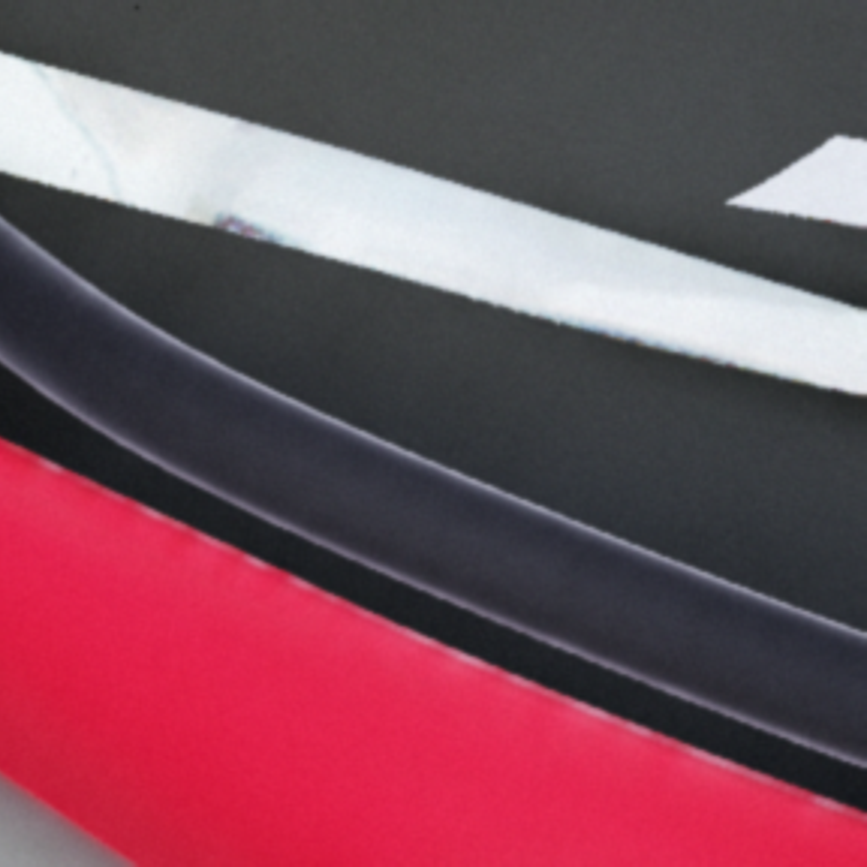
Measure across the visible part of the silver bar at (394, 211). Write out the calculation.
Real size ≈ 1.2 cm
Endpoints: (378, 270), (406, 168)
Size in pixels = √((406 - 378)² + (270 - 168)²) = 106 px
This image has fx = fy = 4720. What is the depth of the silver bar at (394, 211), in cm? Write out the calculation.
Distance from the camera = focal length × real size / size in pixels = 4720 × 1.2 / 106 = 53.4 cm
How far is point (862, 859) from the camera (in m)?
0.47
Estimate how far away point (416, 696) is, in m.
0.49
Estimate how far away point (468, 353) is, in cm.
53.7
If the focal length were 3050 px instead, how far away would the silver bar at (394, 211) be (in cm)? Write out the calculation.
Distance from the camera = focal length × real size / size in pixels = 3050 × 1.2 / 106 = 34.5 cm
